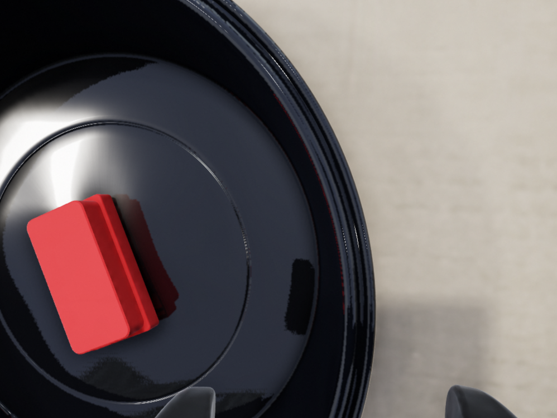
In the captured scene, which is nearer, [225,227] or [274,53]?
[274,53]

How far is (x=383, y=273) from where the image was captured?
12.0cm

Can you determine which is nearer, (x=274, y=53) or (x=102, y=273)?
(x=274, y=53)

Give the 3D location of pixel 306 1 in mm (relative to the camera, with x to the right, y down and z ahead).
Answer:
(7, -52, 120)

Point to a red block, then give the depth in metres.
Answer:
(102, 272), 0.113 metres

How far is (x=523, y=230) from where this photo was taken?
11.4cm

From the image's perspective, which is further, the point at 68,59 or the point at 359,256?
the point at 68,59

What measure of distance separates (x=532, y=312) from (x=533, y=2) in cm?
7.3

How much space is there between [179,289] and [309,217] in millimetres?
41

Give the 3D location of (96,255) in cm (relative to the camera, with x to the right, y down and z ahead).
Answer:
(-4.5, 1.2, 11.3)

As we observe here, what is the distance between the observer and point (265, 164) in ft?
0.398

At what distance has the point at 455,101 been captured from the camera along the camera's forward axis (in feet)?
0.379

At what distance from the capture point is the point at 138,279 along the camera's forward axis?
123 mm

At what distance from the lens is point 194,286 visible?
0.126m

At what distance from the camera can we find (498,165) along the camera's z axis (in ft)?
0.376

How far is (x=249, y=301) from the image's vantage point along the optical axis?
124 millimetres

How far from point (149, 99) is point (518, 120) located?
93 mm

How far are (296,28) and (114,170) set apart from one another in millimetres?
62
